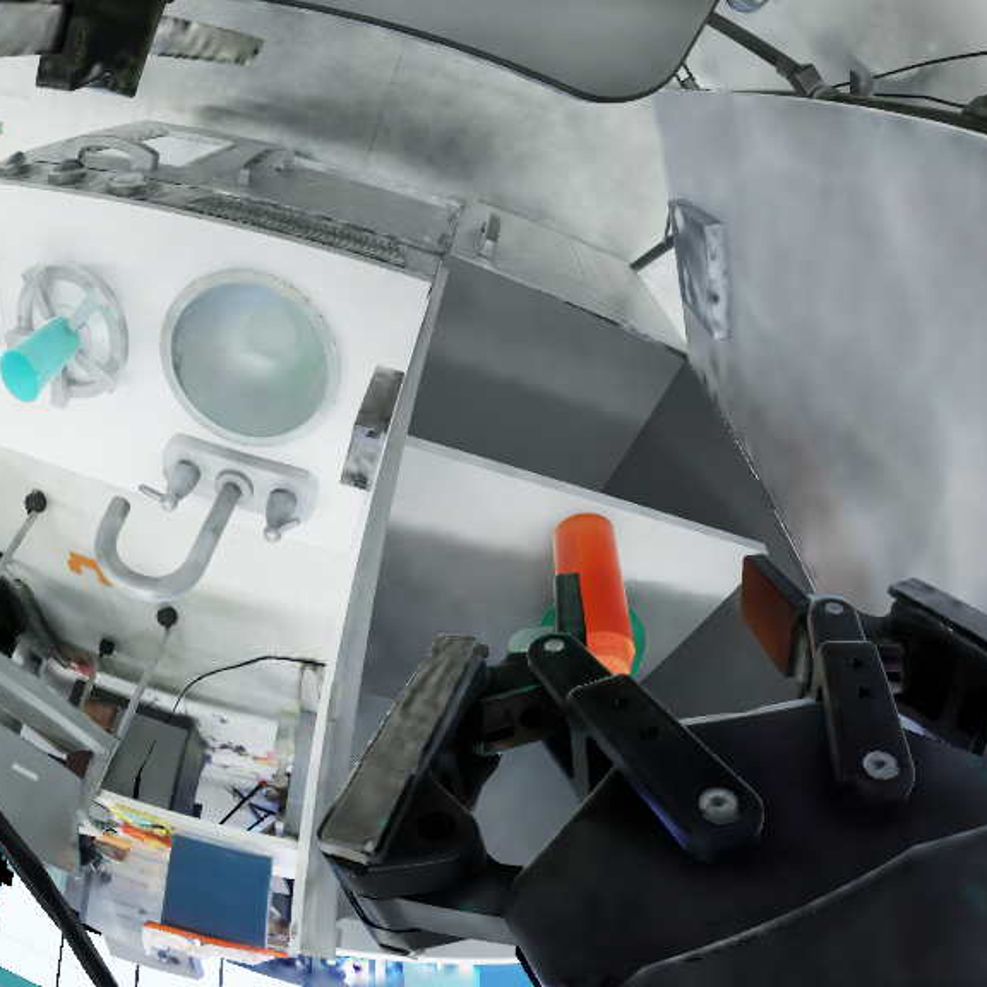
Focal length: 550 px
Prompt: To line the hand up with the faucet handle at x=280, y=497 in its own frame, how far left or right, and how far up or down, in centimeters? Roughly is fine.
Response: The sideways and vertical offset from the gripper's axis to the faucet handle at x=280, y=497 is 27cm left and 5cm down.

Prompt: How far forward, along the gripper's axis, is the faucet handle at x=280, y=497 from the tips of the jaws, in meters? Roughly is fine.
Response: Only counting the approach direction, the faucet handle at x=280, y=497 is forward of the fingertip plane by 0.28m.

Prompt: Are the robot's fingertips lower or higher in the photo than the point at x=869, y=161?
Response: In the photo, the robot's fingertips appear lower than the point at x=869, y=161.

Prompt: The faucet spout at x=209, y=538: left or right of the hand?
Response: Relative to the end effector, the faucet spout at x=209, y=538 falls on the left.

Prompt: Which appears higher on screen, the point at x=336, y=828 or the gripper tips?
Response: In the 2D image, the gripper tips appear higher than the point at x=336, y=828.

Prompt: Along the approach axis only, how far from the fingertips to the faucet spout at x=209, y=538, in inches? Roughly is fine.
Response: The faucet spout at x=209, y=538 lies ahead of the gripper tips, along the gripper axis, by 8in.

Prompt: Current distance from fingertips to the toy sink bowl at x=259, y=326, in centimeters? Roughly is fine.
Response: Measured at the fingertips, my distance to the toy sink bowl at x=259, y=326 is 43cm.

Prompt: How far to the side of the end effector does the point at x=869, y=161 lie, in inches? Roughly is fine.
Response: The left/right gap between the gripper fingers and the point at x=869, y=161 measures 3in right.

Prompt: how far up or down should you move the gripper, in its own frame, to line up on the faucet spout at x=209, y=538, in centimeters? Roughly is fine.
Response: For the arm to point straight at the faucet spout at x=209, y=538, its up/down shift in gripper coordinates is 7cm down.

